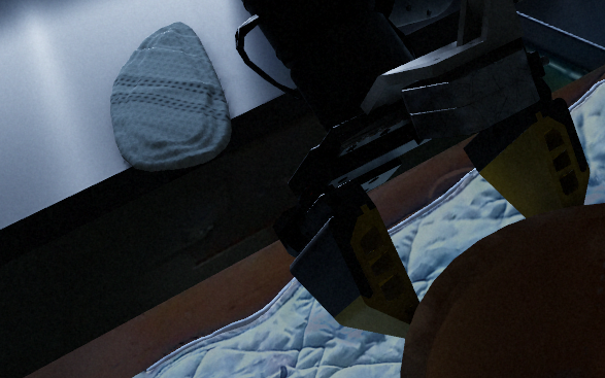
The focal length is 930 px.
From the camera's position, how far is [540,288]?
1.544 ft

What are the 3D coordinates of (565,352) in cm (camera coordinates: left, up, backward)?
(-14.2, -8.9, -50.7)

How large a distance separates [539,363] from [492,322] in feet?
0.199

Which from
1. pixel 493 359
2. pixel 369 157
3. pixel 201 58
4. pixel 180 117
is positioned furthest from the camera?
pixel 201 58

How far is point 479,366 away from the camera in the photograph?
0.480 meters

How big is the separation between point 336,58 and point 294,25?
2.8cm

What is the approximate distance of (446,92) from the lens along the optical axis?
0.366 metres

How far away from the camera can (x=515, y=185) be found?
0.479 m

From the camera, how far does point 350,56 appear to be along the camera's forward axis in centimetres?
44.0

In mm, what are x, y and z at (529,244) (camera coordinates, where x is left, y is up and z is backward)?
(-108, -27, -446)

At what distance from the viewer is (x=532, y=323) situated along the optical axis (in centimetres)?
48.5

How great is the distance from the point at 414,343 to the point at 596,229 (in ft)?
0.399

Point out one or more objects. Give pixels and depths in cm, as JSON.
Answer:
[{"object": "striped cloth", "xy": [176, 133], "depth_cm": 83.4}]

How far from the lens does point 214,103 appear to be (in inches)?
34.50

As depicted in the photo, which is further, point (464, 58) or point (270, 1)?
point (270, 1)

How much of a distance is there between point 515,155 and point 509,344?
0.327 ft

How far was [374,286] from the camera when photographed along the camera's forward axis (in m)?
0.403
